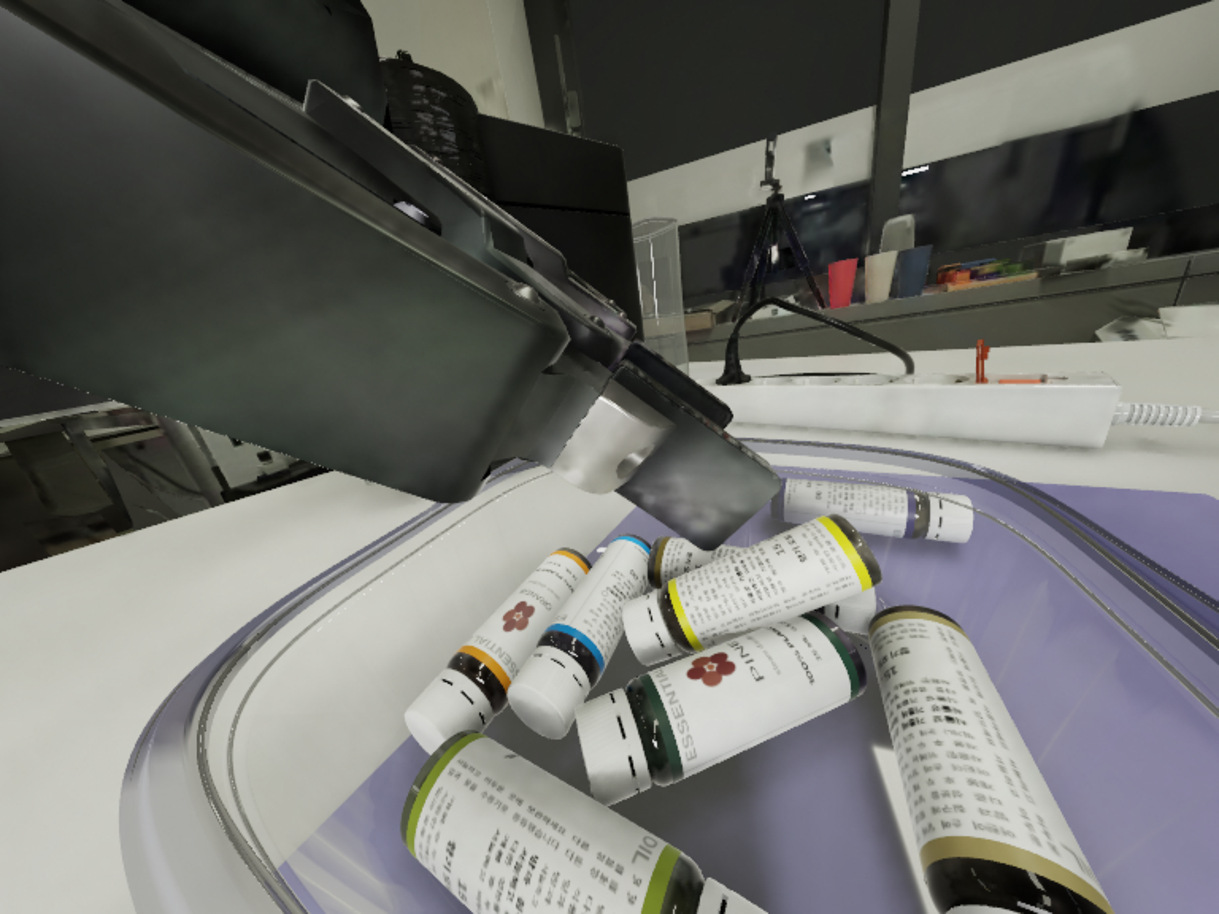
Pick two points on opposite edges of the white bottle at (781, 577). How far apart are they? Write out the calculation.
Real size ≈ 6.3 cm
Endpoints: (666, 624), (866, 544)
Apparent size = √((866 - 666)² + (624 - 544)²) = 215 px
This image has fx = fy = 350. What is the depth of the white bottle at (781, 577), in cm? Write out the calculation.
Distance = focal length · real size / apparent size = 350 · 6.3 / 215 = 10.3 cm
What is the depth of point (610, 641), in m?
0.12
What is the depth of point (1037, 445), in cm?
23.9
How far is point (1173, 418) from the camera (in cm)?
20.5
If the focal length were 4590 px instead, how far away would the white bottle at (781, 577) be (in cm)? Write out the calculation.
Distance = focal length · real size / apparent size = 4590 · 6.3 / 215 = 134.5 cm
